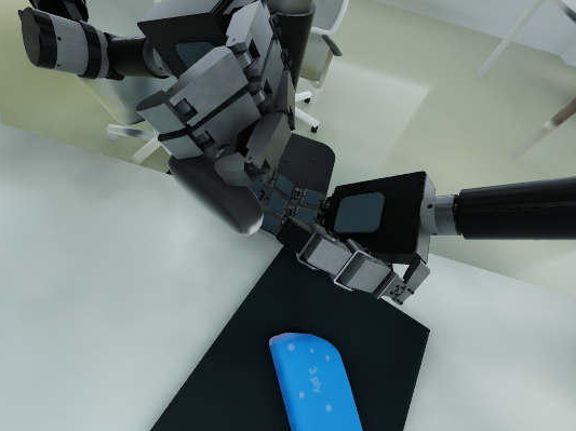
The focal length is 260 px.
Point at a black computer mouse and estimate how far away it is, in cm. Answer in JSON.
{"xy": [236, 214], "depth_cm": 26.3}
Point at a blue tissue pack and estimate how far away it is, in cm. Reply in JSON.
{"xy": [306, 377], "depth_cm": 29.3}
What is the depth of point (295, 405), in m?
0.280
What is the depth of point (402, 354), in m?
0.358
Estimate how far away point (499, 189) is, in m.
0.228
